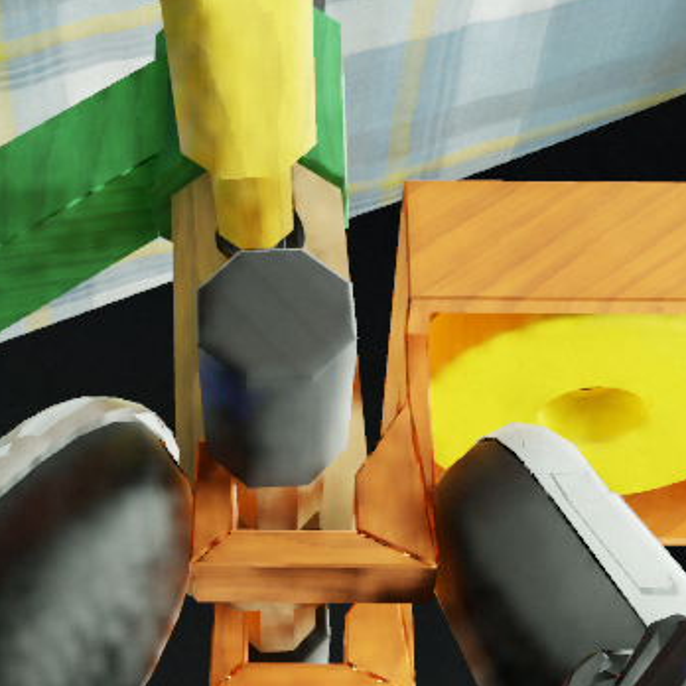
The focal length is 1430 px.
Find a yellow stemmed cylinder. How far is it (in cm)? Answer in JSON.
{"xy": [251, 107], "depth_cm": 14.7}
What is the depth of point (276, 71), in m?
0.144
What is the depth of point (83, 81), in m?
0.333
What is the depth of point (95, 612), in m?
0.128
